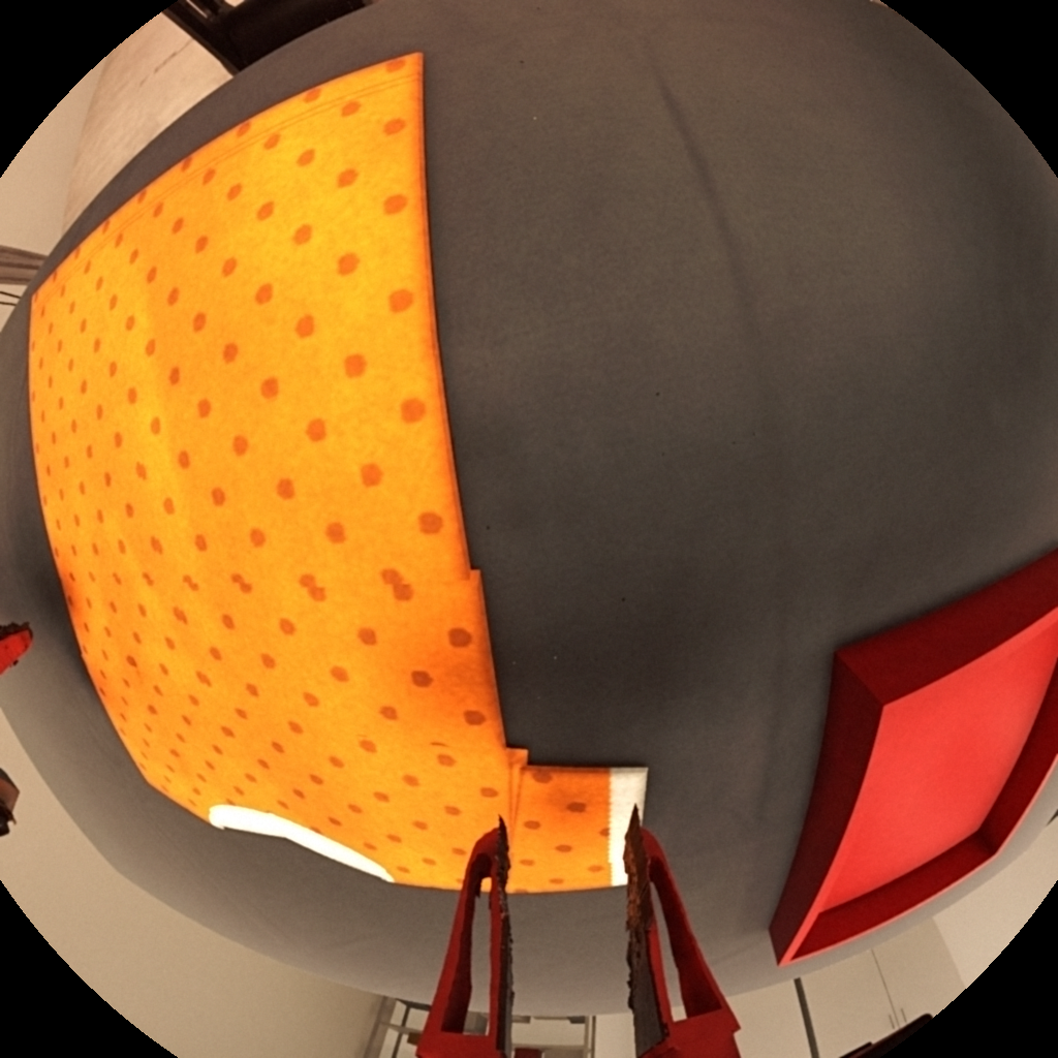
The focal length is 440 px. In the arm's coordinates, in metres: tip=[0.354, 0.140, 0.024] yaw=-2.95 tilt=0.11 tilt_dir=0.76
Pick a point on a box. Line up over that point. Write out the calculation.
Box: pixel (938, 748)
Going straight down, the gripper lands at: (569, 698)
Offset right in the picture ~ 0.215 m
Offset up in the picture ~ -0.055 m
Picture right, in the arm's axes = (cos(yaw), sin(yaw)) = (cos(-2.95), sin(-2.95)) = (-0.982, -0.190)
Picture up, in the arm's axes = (-sin(yaw), cos(yaw)) = (0.190, -0.982)
Move = offset right * picture right + offset up * picture up = 0.215 * (-0.982, -0.190) + (-0.055) * (0.190, -0.982) = (-0.222, 0.013) m
Goal = tip + move = (0.354, 0.140) + (-0.222, 0.013) = (0.132, 0.153) m
Distance to move = sqrt((-0.222)**2 + 0.013**2) = 0.222 m
Lined up before the move (within 0.02 m)? 0.222 >= 0.02, so no
